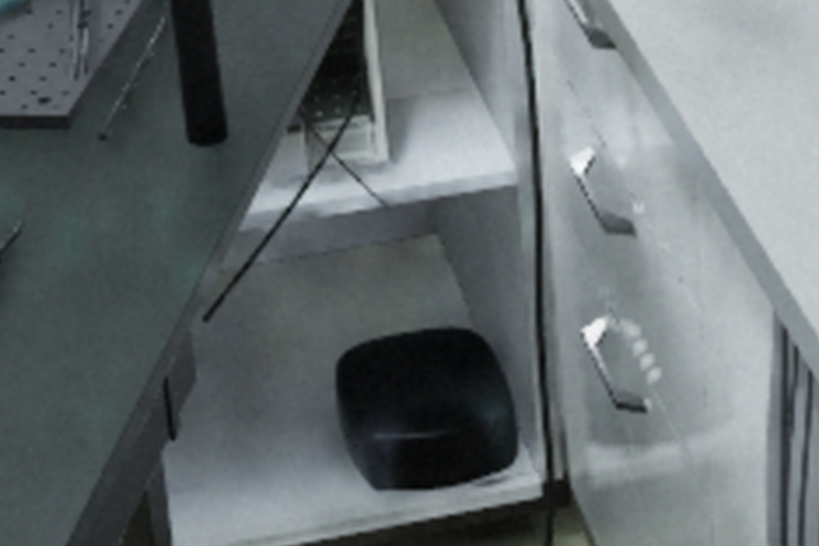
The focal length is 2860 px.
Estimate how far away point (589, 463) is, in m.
3.086
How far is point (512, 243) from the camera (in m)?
3.182
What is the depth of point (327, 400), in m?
3.418
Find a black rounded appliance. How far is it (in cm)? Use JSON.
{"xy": [456, 379], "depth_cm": 330.1}
